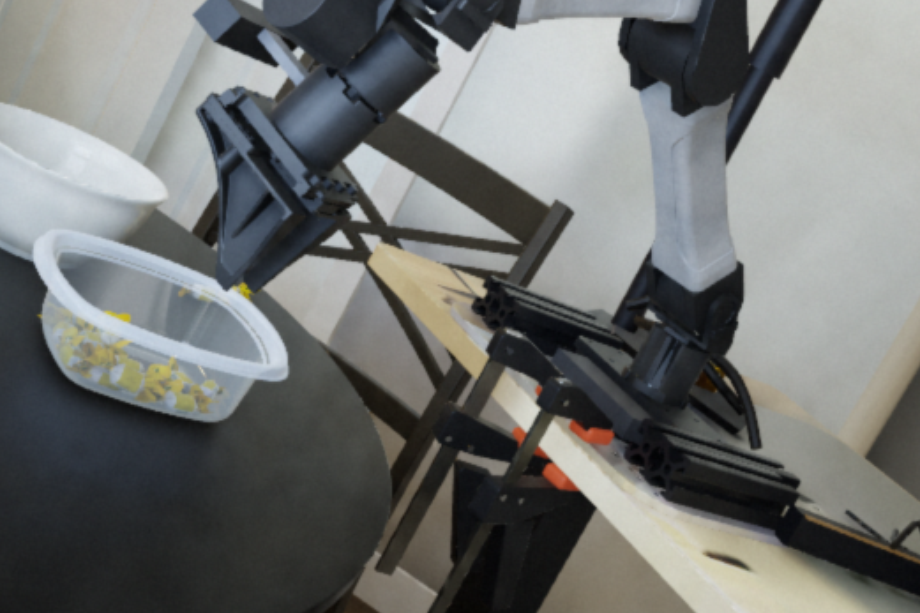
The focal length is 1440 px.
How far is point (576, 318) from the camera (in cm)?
146.7
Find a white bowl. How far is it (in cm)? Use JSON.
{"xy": [23, 186], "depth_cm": 106.2}
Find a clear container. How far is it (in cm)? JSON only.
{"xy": [184, 327], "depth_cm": 107.8}
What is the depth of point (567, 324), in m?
1.43
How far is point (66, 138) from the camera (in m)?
1.20
